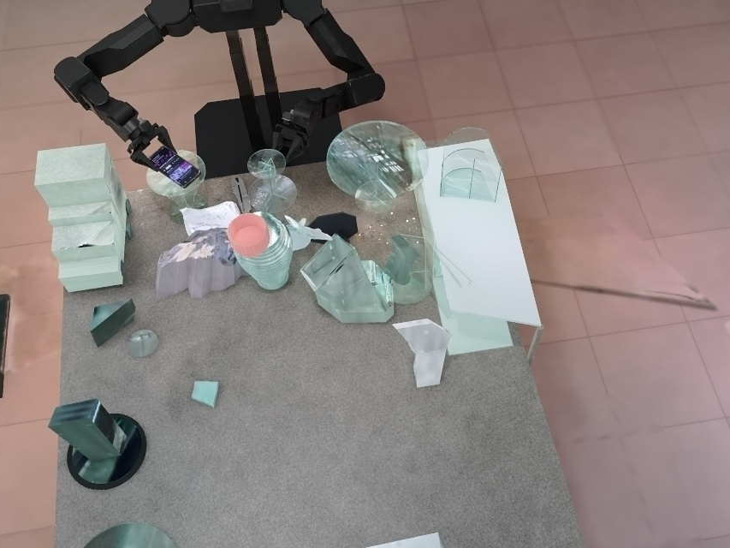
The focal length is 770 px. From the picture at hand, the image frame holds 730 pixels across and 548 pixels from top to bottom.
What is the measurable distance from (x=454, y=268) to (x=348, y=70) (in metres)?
0.947

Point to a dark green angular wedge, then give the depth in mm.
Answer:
(110, 323), 2110 mm

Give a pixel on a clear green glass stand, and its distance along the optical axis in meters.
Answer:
(274, 188), 2.374 meters

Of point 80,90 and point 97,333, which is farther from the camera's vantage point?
point 80,90

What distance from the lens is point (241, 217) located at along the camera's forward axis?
6.428 feet

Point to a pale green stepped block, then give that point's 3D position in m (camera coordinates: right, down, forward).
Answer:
(73,211), at (-0.804, -0.171, 2.165)

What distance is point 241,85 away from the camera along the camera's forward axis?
2.833 meters

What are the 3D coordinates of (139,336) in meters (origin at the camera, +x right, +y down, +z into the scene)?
(-0.624, 0.172, 2.163)

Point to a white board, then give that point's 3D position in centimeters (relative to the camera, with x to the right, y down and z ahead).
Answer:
(493, 252), at (34.0, -5.8, 203.8)

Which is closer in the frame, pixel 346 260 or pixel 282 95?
pixel 346 260

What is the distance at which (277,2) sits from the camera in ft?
7.868

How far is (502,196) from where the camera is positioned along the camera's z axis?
2.131 metres

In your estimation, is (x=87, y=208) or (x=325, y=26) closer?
(x=87, y=208)

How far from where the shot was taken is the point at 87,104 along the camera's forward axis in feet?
7.462

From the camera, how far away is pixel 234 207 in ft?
7.792

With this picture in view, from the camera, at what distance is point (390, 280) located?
2.156m

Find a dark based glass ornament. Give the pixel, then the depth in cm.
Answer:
[119,451], 196.1 cm

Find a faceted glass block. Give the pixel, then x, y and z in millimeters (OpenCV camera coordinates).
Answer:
(337, 262), at (-74, -31, 2110)

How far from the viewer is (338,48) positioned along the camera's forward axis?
8.227 feet

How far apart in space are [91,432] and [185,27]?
4.227ft

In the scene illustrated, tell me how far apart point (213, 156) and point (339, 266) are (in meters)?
1.379

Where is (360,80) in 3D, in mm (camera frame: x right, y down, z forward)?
(-14, -635, 2536)

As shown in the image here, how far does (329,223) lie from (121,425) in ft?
2.541
